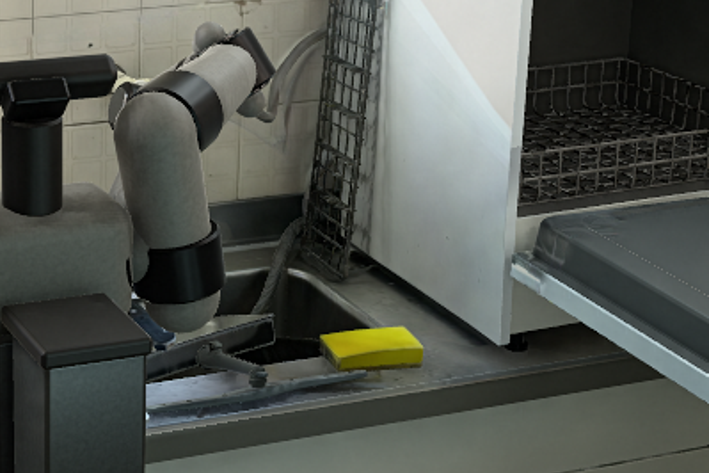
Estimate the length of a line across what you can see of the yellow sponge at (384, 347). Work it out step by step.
Physical size ≈ 13.1 cm
Opposite edges: (321, 353), (422, 345)
Size in pixels = √((422 - 321)² + (353 - 345)²) = 101 px
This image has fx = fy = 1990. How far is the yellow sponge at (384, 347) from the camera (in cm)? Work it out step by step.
Distance = focal length · physical size / size in pixels = 1990 · 13.1 / 101 = 258.1 cm
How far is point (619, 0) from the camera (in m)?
3.04
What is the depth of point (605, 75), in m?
3.07
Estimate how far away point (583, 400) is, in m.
2.69
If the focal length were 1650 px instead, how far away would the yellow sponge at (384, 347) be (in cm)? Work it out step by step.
Distance = focal length · physical size / size in pixels = 1650 · 13.1 / 101 = 214.0 cm
